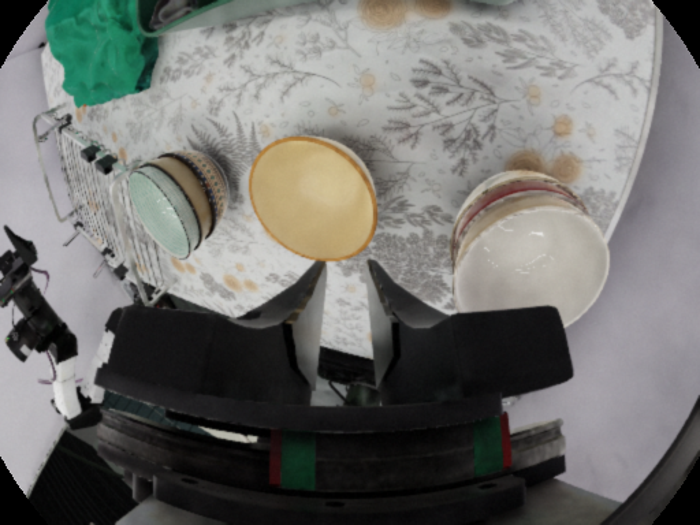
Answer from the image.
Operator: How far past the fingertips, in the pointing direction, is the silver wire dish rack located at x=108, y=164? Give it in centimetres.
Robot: Approximately 16.6 centimetres
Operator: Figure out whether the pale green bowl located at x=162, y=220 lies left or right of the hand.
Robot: Left
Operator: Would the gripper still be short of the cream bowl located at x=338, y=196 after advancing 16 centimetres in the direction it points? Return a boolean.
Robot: False
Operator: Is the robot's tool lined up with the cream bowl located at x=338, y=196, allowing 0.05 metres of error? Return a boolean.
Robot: False
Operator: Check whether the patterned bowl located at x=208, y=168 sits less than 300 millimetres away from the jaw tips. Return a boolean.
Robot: True
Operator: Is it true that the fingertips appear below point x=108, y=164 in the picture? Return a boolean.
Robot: True
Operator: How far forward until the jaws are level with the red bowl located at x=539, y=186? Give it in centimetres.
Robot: Approximately 3.2 centimetres
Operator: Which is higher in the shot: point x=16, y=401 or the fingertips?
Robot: The fingertips
